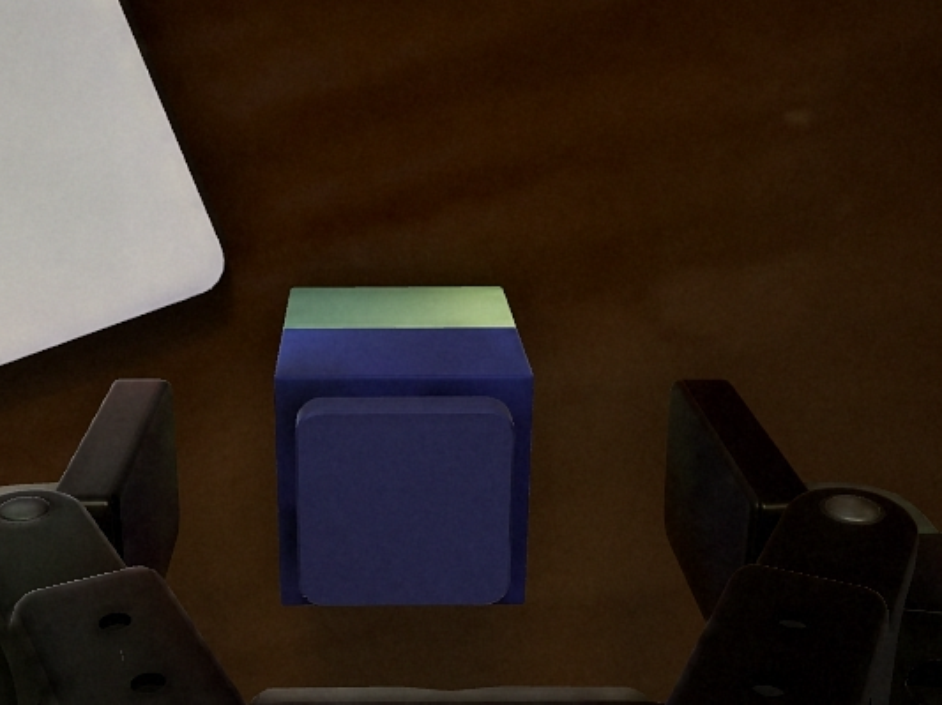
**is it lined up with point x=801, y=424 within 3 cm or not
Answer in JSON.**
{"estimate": false}

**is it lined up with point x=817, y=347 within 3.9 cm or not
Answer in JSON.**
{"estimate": false}

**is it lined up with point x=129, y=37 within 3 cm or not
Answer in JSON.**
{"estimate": false}

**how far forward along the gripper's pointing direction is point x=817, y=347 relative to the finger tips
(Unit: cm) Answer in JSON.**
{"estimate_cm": 2.9}

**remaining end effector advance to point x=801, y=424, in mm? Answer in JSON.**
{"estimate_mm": 29}

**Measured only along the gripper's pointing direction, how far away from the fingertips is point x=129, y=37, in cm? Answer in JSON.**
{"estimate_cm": 2.1}

